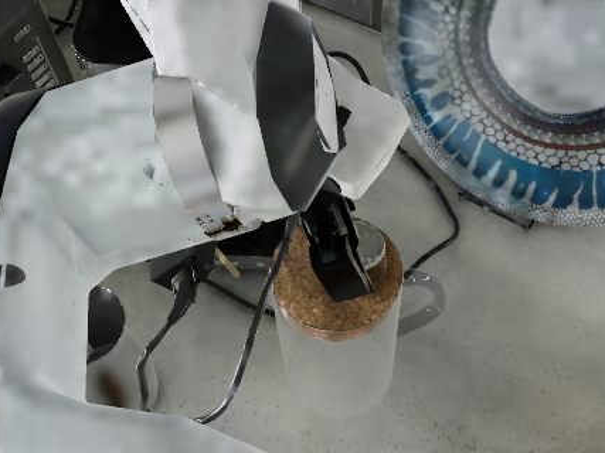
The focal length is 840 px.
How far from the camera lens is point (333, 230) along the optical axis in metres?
0.58

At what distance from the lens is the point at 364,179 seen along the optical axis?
1.591ft

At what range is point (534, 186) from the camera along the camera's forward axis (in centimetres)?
96.7

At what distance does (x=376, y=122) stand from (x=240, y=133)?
0.453ft

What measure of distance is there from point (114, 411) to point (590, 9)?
74.9cm

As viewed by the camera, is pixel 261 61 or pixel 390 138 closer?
pixel 261 61

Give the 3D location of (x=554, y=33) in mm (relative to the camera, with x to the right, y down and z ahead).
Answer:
(269, -207, 891)

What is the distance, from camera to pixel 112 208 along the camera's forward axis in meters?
0.39

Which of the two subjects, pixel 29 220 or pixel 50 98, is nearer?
pixel 29 220

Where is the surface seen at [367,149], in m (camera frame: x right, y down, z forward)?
(0.038, -0.045, 0.485)

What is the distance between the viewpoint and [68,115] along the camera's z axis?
396 millimetres

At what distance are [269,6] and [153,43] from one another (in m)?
0.06

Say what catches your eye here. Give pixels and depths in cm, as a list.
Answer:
- glass pitcher (349, 365): 74.1 cm

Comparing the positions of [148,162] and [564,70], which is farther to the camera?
[564,70]

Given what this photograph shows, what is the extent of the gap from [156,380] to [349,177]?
466mm

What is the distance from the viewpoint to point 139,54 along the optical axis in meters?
0.68

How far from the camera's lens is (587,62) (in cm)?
88.6

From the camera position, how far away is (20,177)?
39.1 cm
